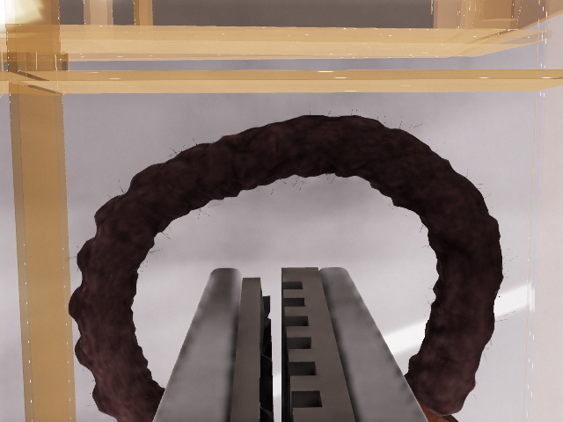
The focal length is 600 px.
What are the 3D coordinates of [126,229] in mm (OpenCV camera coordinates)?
(-21, 3, 82)

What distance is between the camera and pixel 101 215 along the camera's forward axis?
0.084m

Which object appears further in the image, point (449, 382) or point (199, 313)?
point (449, 382)

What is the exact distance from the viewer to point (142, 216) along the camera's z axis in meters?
0.082

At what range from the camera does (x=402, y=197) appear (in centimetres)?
8.4

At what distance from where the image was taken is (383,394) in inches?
1.66

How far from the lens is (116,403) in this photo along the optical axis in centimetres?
8.6

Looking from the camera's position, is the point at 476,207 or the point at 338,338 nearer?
the point at 338,338

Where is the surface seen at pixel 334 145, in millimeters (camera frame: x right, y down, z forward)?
(7, -9, 83)

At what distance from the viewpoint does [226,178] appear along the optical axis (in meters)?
0.082

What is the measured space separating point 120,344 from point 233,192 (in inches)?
1.07

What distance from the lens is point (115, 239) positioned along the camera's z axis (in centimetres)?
8.3

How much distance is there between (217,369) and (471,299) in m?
0.048

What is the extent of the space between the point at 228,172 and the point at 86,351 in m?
0.032

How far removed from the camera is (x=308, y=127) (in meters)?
0.084

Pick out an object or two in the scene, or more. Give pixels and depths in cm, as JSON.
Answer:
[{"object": "dark brown braided hair tie", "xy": [105, 291], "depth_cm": 8.4}, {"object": "transparent divided box", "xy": [33, 86], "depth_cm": 7.8}]

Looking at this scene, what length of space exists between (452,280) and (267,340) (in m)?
0.037

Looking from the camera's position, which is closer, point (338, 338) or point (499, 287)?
point (338, 338)
